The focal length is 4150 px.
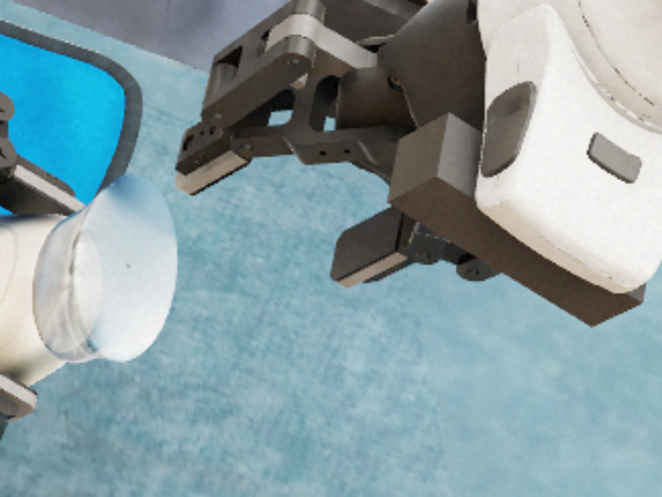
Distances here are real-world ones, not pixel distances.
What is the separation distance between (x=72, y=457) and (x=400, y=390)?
0.141 m

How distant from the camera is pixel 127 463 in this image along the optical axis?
1698 millimetres

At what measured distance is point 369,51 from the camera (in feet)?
4.621

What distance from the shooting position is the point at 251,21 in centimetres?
202.7

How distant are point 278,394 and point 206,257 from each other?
7.4 cm

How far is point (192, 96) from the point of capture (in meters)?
1.808

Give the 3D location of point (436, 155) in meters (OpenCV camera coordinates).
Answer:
(0.034, -0.030, 1.323)

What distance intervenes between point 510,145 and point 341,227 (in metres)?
0.463

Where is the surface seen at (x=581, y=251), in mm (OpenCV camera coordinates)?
(80, 1, 1320)

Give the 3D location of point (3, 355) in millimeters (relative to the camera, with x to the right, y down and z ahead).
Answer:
(-126, 41, 1589)

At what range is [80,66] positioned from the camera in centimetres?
181.2

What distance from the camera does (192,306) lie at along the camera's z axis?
5.724 feet

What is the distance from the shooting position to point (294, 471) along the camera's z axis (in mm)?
1702

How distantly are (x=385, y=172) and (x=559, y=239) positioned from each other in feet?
0.447

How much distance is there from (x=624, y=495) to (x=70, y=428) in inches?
9.03

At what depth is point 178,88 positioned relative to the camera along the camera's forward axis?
71.26 inches

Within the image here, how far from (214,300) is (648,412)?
0.188m

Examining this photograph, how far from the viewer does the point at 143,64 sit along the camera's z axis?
1.816 meters
